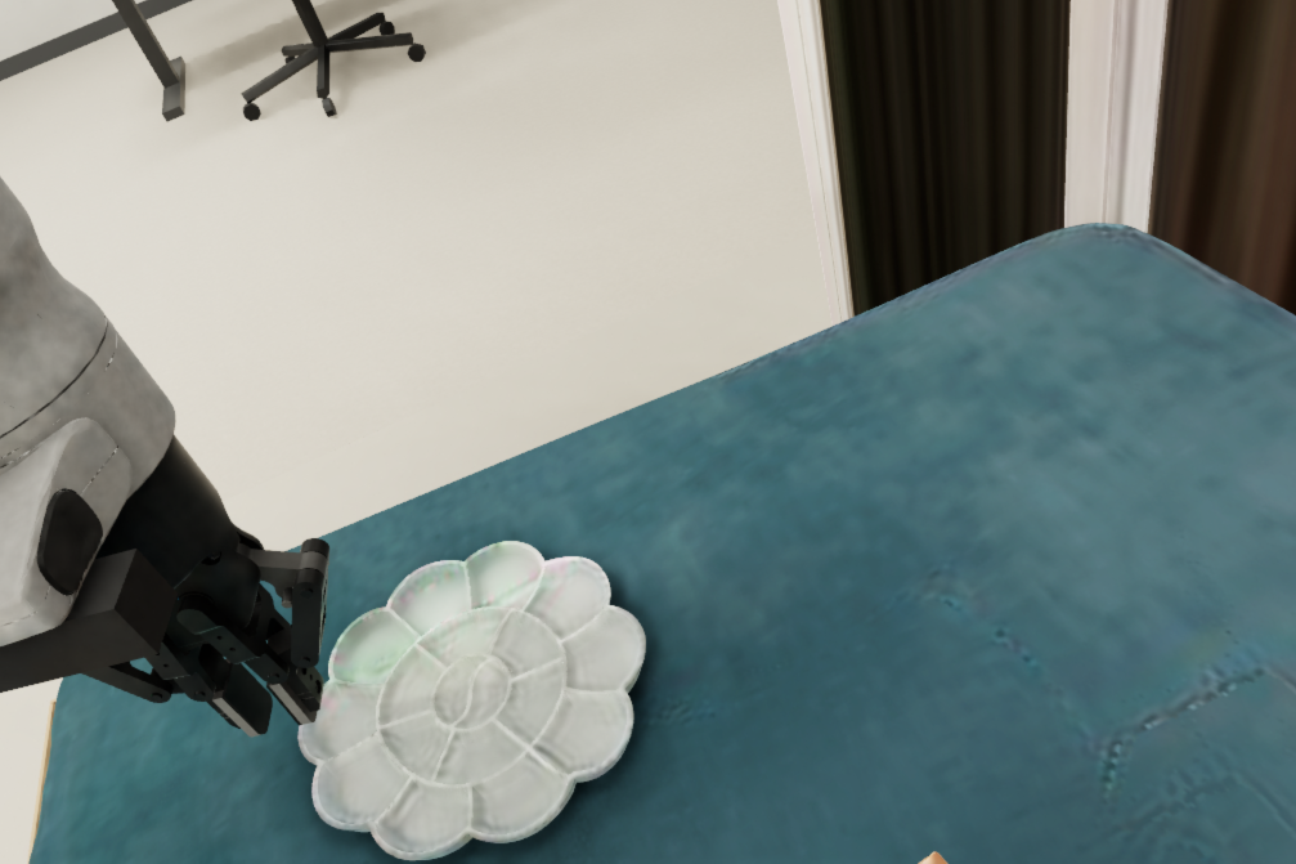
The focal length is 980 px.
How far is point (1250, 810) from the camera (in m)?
0.35
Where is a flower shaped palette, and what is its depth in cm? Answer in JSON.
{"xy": [488, 643], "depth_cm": 50.4}
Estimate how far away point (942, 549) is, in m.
0.47
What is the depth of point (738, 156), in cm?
215.3
